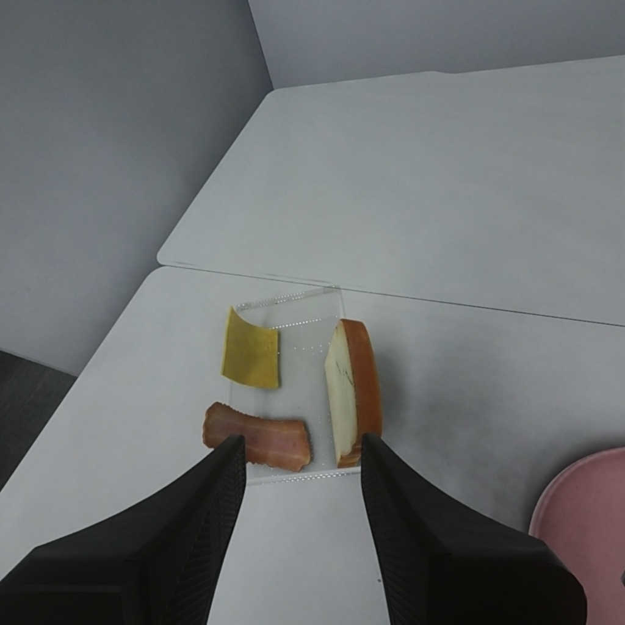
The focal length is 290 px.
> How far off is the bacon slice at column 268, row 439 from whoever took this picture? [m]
0.312 m
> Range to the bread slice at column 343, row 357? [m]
0.229 m
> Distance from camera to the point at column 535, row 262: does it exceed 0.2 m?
yes
